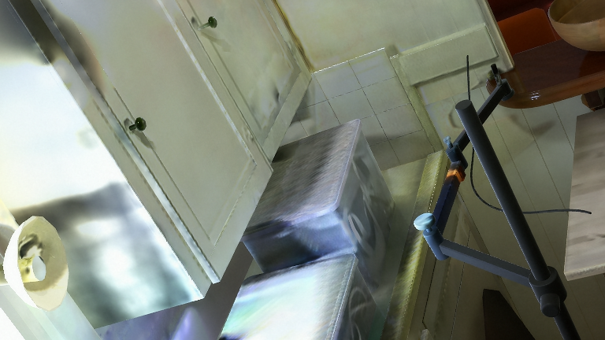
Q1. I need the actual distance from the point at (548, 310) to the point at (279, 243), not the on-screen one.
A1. 0.96 m

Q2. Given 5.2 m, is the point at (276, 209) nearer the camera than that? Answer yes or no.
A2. yes

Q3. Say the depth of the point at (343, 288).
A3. 2.26 m

